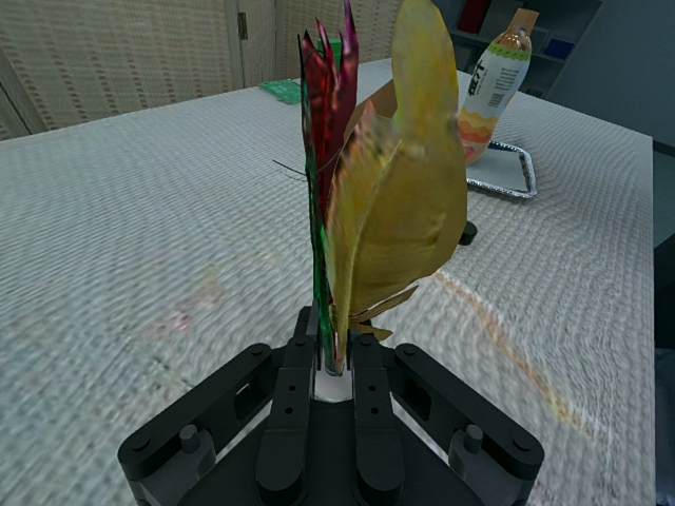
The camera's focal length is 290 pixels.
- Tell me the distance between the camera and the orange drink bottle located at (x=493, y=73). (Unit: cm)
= 40.8
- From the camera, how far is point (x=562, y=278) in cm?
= 35.2
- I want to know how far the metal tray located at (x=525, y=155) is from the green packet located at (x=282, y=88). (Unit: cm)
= 50.7
